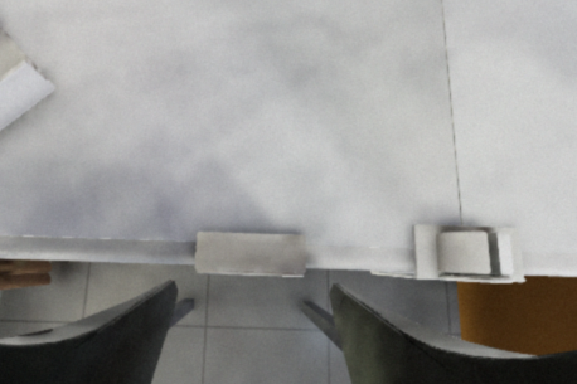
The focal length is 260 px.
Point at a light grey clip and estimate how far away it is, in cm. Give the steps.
Position in the image: (267, 258)
Edge pixels: (196, 252), (306, 256)
Span in the image = √((306 − 196)² + (256 − 252)²) = 110 px
Physical span ≈ 6.0 cm
Distance = focal length × physical span / span in the image = 260 × 6.0 / 110 = 14.2 cm
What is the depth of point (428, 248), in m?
0.149
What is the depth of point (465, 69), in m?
0.170
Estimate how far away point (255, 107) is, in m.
0.164
